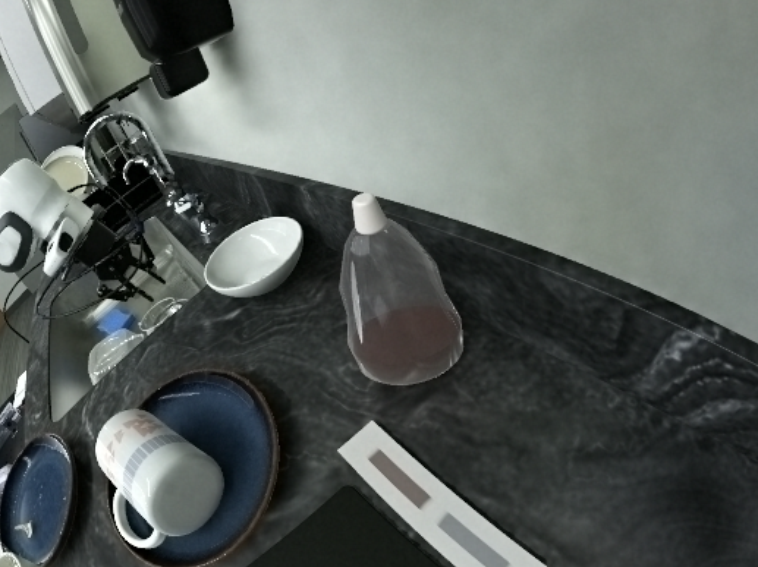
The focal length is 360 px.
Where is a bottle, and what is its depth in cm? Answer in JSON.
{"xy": [387, 271], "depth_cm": 23.5}
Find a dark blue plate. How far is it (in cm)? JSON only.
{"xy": [28, 497], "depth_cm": 29.0}
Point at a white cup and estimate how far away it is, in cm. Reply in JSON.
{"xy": [151, 460], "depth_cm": 22.0}
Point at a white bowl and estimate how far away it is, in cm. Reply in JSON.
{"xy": [255, 251], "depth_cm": 51.3}
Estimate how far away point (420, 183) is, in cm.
30.9
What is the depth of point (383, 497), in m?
0.242
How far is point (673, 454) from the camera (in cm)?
18.6
